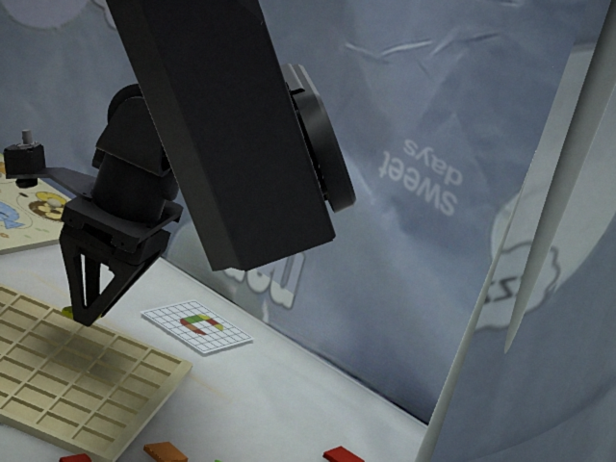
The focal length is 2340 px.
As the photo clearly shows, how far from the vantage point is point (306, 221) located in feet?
4.933

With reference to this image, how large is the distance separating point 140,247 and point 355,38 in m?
0.290

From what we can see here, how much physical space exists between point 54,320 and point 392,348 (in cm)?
28.9

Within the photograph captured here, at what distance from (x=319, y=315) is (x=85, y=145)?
12.30 inches

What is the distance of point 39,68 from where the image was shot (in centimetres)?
221.4

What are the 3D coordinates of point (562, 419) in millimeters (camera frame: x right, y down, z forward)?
(126, 93, 1159)

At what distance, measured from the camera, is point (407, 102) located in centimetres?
194.6

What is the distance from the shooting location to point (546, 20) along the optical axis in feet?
6.252

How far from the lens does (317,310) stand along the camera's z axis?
2.027m

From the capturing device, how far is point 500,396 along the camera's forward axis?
1077 mm

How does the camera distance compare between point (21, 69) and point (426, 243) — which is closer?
point (426, 243)

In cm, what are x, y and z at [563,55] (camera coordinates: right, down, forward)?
(20.8, -14.3, 190.4)

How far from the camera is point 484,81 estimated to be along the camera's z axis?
1.925 metres

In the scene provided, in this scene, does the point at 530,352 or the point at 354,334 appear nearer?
the point at 530,352

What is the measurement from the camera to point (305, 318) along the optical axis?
2.037 metres

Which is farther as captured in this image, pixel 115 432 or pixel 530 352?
pixel 115 432

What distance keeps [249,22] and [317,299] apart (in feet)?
2.200
